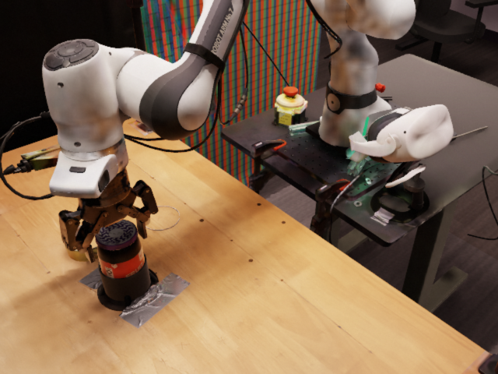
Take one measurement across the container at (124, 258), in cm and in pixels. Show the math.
True size ~ 7.1 cm
Edge pixels: (100, 264), (143, 254)
Size in the image = sqrt((143 - 100)**2 + (264 - 254)**2) = 44 px
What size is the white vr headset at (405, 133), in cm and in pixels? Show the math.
True size ~ 22.6 cm
Edge pixels: (349, 138), (453, 130)
Size in the image = sqrt((453 - 349)**2 + (138 - 130)**2) = 104 px
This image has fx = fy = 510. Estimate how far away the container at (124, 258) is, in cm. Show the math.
Depth = focal length * true size / size in the image = 510 * 7.1 / 44 = 82.3 cm
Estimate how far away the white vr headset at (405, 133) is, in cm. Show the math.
Depth = focal length * true size / size in the image = 510 * 22.6 / 104 = 110.8 cm
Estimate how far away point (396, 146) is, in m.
1.04
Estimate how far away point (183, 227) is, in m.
1.06
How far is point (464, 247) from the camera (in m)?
2.33
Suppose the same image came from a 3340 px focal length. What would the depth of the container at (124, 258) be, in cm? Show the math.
Depth = focal length * true size / size in the image = 3340 * 7.1 / 44 = 539.0 cm
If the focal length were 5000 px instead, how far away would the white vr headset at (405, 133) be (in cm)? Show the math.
Depth = focal length * true size / size in the image = 5000 * 22.6 / 104 = 1086.5 cm
